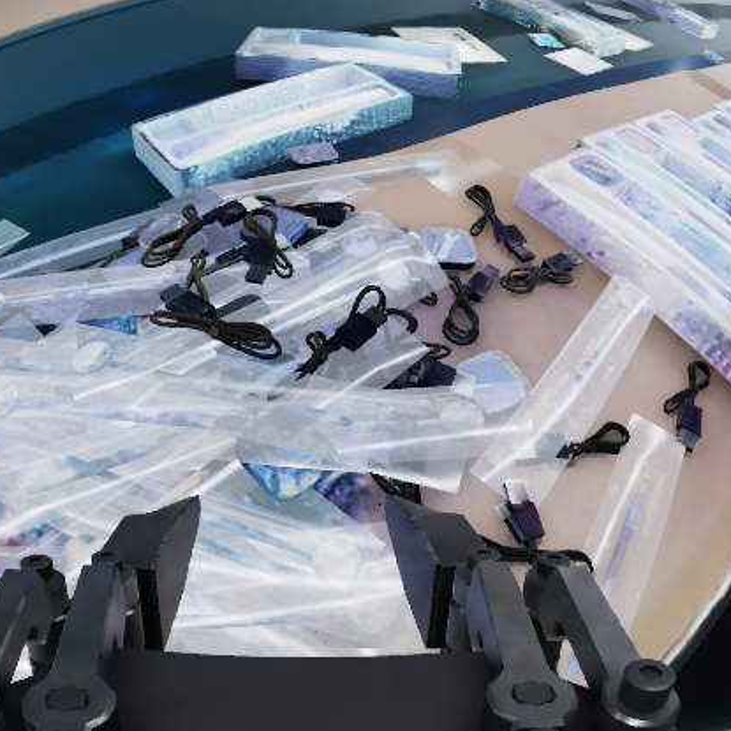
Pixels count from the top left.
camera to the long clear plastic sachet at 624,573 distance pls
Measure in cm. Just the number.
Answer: 27
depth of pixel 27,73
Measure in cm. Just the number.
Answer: 64
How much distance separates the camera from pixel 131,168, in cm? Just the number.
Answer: 49
